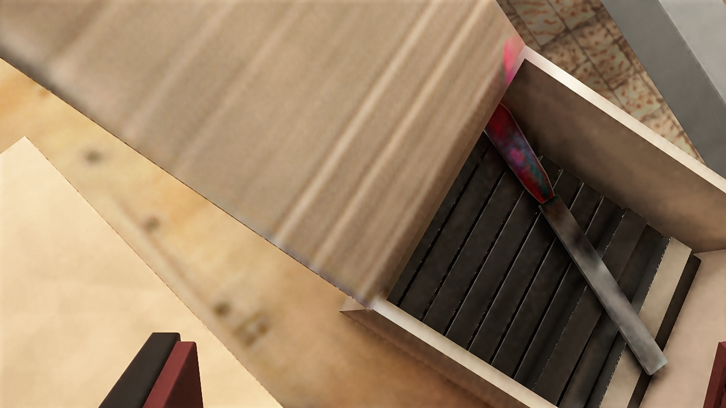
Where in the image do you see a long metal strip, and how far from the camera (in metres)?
(666, 264), 0.319 metres

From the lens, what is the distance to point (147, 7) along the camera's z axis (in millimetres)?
178

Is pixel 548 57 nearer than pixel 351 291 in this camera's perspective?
No

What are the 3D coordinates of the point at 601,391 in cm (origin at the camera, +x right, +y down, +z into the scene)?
(12.0, 9.5, 30.3)

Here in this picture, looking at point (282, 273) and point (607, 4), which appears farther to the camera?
point (607, 4)

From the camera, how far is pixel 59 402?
0.705 feet

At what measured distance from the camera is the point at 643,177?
1.005ft

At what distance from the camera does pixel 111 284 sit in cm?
22.5

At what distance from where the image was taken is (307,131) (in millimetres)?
213

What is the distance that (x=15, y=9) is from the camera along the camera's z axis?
0.158 metres

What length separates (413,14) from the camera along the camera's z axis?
0.236m

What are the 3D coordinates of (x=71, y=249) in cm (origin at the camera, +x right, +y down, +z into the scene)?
(-10.9, 1.7, 22.5)

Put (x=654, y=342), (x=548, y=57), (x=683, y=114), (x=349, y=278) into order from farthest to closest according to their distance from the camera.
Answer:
(x=548, y=57), (x=683, y=114), (x=654, y=342), (x=349, y=278)

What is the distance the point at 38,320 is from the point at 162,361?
0.154 meters

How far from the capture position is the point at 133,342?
0.732 ft

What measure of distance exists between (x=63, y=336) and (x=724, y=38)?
52.2 centimetres

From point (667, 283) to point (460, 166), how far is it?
145 mm

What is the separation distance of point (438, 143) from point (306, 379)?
0.482ft
